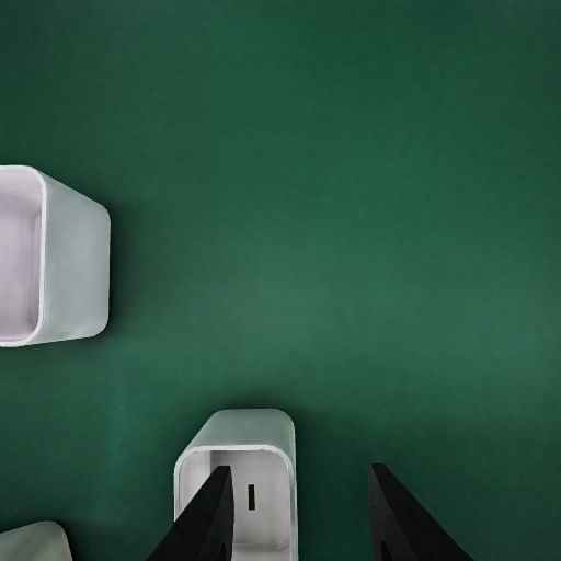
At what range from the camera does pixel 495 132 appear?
15.6 centimetres

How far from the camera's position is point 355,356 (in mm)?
153

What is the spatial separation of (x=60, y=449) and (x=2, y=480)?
2.2 centimetres

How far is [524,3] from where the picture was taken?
159 millimetres

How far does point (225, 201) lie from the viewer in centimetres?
15.8

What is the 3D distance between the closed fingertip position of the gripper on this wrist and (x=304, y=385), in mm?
50

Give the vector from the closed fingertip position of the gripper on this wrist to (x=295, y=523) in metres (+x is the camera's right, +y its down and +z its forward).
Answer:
(-0.001, 0.011, 0.005)

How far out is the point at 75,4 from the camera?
16.4 cm

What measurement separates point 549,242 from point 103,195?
0.496ft

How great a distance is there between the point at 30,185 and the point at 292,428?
0.103 meters

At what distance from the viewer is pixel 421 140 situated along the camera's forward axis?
6.18 inches

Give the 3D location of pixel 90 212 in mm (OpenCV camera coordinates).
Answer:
(-58, -21, 140)

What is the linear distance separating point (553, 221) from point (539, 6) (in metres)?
0.075

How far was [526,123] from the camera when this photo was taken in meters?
0.156

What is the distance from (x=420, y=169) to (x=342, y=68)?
44mm

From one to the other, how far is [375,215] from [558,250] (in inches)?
2.41

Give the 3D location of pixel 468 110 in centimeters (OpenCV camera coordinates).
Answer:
(6.4, -5.8, 15.7)

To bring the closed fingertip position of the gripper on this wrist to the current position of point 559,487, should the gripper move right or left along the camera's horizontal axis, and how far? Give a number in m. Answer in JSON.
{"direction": "right", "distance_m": 0.085}

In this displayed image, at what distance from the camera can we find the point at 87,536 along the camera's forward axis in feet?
0.498

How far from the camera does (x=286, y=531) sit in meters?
0.148

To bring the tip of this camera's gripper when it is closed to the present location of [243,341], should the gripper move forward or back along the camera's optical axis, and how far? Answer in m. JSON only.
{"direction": "forward", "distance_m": 0.050}

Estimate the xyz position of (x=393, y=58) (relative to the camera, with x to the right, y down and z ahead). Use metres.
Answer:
(0.039, -0.076, 0.159)
